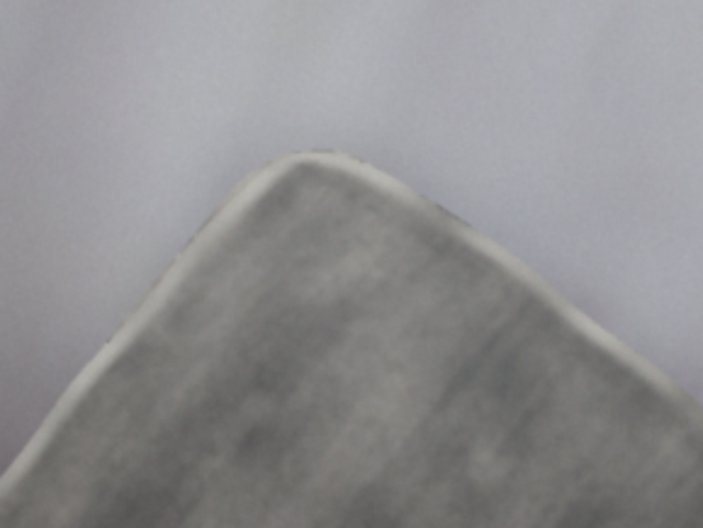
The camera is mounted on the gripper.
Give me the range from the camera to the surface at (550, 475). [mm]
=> The depth is 78 mm.
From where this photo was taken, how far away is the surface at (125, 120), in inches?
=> I'd estimate 3.0 in.
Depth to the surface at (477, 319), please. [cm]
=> 7.6 cm, roughly.
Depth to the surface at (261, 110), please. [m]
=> Around 0.076 m.
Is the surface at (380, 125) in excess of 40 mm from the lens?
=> Yes.
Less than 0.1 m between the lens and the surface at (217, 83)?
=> Yes.
